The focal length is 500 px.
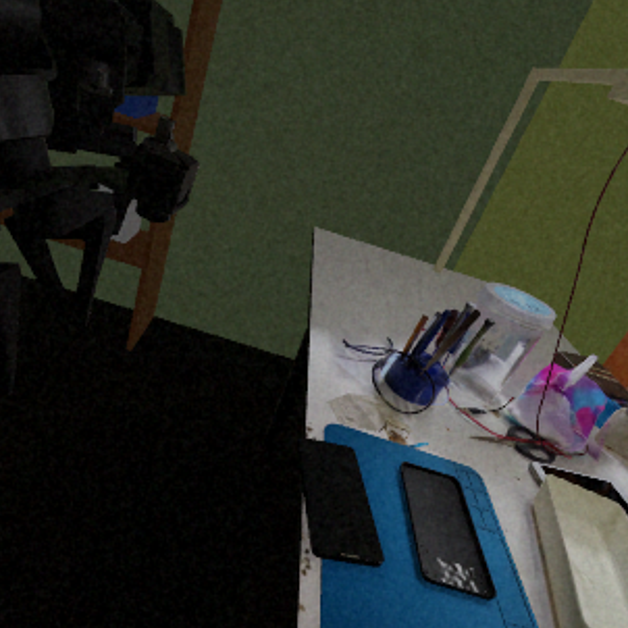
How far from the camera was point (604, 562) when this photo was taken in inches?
22.89

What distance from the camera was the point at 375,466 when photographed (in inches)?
22.92

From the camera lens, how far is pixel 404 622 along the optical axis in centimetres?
42.3

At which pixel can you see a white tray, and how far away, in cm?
(587, 543), 59.9 cm

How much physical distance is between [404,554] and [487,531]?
0.123m

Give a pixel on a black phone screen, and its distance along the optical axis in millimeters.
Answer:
[337, 489], 517 millimeters

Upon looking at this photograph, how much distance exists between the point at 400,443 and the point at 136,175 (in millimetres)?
514

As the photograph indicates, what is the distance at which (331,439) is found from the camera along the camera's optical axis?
0.596 metres

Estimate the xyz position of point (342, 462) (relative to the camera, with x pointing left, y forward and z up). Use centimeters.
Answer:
(-2.4, 55.6, -16.6)

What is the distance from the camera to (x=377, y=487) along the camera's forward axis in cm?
55.3

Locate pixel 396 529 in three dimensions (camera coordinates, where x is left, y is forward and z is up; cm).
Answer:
(-7.5, 51.0, -21.7)

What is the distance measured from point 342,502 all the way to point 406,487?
0.294 ft

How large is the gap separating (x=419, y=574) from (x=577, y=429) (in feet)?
1.276

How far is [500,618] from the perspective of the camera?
18.29 inches

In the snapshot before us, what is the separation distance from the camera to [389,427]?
0.663m

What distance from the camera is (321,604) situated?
0.408 metres
